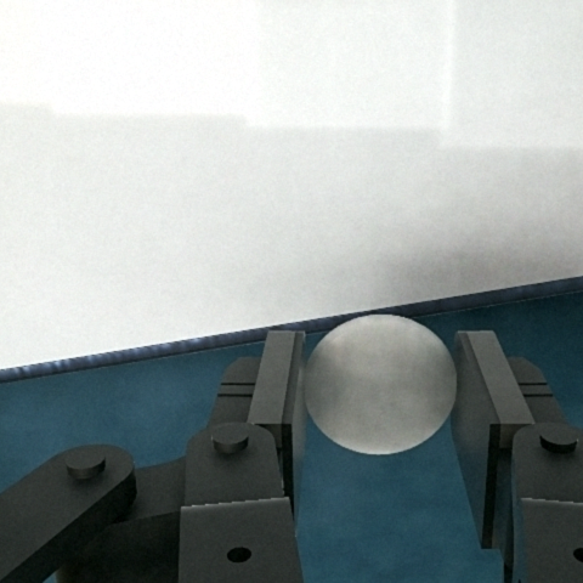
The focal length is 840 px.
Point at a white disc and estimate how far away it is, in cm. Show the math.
Position in the image: (379, 412)
Edge pixels: (305, 384), (456, 384)
Apparent size = 456 - 305 = 151 px
Real size ≈ 2.8 cm
Distance from the camera = focal length · real size / apparent size = 840 · 2.8 / 151 = 15.6 cm
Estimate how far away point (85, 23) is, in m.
0.181
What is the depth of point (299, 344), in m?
0.147
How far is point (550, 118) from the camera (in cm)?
18.5
